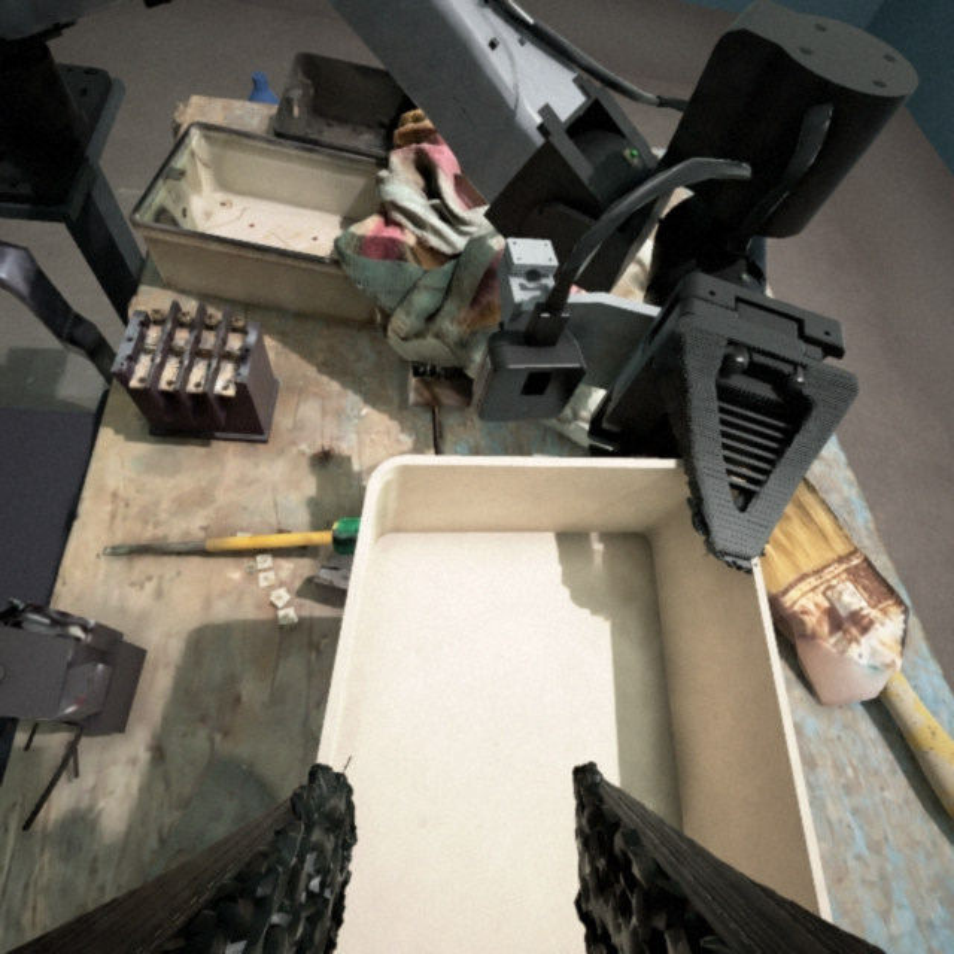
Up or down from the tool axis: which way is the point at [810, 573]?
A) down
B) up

A

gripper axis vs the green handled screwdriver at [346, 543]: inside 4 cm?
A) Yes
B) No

B

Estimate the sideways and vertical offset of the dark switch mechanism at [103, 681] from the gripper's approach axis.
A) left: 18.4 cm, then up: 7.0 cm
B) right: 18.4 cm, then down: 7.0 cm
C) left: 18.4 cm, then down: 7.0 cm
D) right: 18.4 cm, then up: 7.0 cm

C

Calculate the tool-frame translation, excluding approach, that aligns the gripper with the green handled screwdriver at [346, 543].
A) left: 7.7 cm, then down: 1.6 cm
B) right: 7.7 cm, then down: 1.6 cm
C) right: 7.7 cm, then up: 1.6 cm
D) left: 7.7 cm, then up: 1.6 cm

A

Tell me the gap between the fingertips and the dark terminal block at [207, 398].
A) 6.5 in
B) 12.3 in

B

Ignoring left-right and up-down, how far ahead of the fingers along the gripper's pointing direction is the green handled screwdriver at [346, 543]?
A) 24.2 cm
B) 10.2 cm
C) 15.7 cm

A

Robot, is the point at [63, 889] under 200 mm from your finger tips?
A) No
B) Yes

A

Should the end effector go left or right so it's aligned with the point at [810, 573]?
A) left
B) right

B

